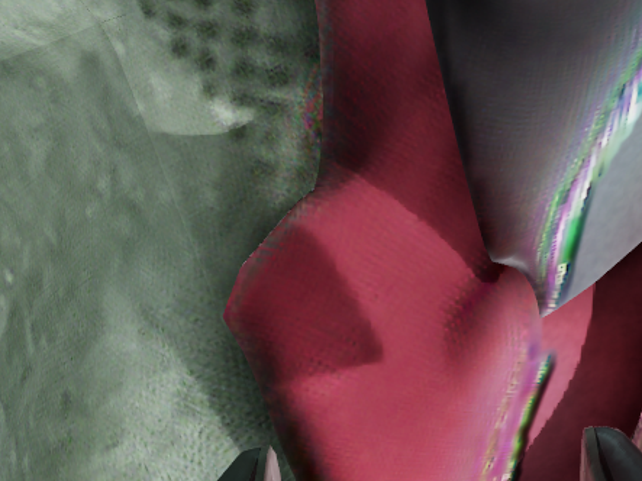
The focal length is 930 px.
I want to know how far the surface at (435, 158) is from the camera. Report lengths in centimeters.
11.8 cm
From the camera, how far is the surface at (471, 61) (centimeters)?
8.9 cm
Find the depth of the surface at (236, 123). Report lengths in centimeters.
12.7 cm
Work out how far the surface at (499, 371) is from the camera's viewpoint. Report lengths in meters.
0.121 m
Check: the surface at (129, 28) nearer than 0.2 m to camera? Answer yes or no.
yes
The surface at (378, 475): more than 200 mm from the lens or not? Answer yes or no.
no
